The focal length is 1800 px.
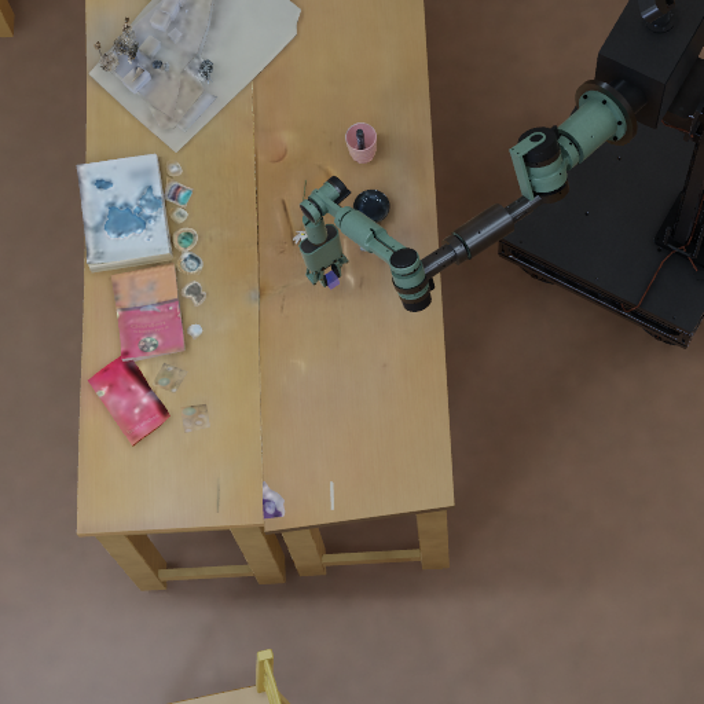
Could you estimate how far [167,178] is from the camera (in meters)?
4.558

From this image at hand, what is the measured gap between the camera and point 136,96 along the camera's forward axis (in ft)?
15.209

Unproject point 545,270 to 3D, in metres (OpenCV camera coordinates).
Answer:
(0.528, -0.224, 4.911)

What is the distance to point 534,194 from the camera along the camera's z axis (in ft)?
12.960

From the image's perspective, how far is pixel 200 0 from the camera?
4.710 metres

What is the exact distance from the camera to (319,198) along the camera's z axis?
13.166ft

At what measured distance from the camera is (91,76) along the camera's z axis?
4.660 m

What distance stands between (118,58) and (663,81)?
1.496m

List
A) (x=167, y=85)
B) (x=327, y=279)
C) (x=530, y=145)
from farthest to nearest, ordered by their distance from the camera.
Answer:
1. (x=167, y=85)
2. (x=327, y=279)
3. (x=530, y=145)

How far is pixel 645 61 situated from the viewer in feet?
12.923

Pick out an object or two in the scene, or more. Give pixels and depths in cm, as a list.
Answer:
- decorated off-white sheet (198, 57): 466.0 cm
- flat pink-red packet (118, 381): 437.7 cm

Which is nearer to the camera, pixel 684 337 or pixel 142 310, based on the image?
pixel 142 310

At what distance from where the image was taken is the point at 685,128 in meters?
4.202

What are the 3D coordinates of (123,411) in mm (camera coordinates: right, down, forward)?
(-554, 145, 4350)

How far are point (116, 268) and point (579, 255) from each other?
124.4 cm

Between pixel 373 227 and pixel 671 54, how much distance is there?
760 mm

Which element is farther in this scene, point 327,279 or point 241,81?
point 241,81

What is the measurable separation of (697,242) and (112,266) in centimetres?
150.1
